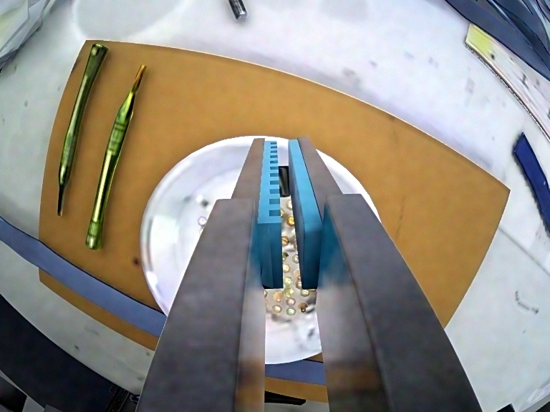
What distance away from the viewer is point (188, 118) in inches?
4.56

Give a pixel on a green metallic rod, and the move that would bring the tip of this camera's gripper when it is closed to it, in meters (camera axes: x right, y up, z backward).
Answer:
(88, 81), offset (-0.101, 0.051, -0.017)

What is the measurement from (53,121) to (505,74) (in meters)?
0.326

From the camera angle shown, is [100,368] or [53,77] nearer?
[53,77]

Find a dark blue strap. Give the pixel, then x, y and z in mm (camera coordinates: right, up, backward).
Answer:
[528, 164], at (191, 31, -132)

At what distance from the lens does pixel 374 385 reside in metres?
0.016

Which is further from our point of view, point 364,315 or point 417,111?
point 417,111

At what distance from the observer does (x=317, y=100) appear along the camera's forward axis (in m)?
0.114

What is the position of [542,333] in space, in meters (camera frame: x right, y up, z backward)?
(0.324, -0.155, -0.172)

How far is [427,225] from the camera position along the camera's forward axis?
125 mm

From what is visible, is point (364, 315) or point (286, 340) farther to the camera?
point (286, 340)

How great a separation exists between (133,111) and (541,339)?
457 mm

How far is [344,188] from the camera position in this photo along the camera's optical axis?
0.352 ft

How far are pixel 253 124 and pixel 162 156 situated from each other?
0.047m

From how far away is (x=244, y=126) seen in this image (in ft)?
0.383

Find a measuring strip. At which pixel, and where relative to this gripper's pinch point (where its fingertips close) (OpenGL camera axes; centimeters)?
(480, 38), offset (14.1, 10.2, -3.0)

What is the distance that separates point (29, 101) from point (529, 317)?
0.498m

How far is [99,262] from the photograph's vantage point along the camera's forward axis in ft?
0.431

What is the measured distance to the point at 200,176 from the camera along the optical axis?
0.112 metres

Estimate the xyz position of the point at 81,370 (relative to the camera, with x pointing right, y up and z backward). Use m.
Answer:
(-1.269, -1.081, -1.165)
